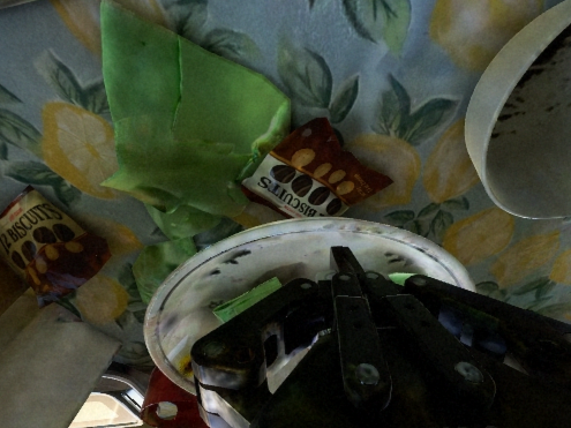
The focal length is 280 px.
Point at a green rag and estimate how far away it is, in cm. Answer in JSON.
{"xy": [183, 155], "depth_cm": 20.4}
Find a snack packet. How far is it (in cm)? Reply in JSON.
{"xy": [32, 219], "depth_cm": 24.4}
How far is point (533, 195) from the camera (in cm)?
21.8
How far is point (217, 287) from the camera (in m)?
0.305
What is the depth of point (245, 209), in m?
0.267
